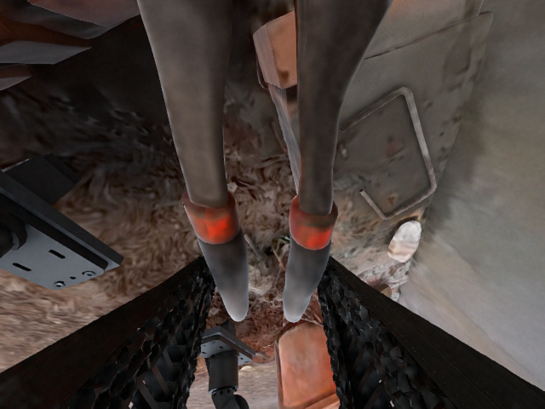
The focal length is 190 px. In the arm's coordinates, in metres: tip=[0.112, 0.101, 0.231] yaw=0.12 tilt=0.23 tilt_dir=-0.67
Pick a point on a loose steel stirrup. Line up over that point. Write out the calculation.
Loose steel stirrup: pixel (420, 135)
Spot straight below the gripper: (243, 129)
Offset right in the picture ≈ 0.165 m
Offset up in the picture ≈ 0.030 m, after correcting for the viewing angle (in raw pixels, the point is below the landing spot)
Picture right, in the arm's axes = (cos(yaw), sin(yaw)) = (cos(0.12), sin(0.12)) = (0.993, 0.120)
Picture up, in the arm's axes = (-sin(yaw), cos(yaw)) = (-0.120, 0.993)
Move = offset right × picture right + offset up × picture up = 0.165 × (0.993, 0.120) + 0.030 × (-0.120, 0.993) = (0.160, 0.050) m
Target = tip + move = (0.112, 0.101) + (0.160, 0.050) = (0.272, 0.151) m
Length of the move = √(0.160² + 0.050²) = 0.168 m
Already lined up (within 0.02 m)? 0.168 ≥ 0.02, so no
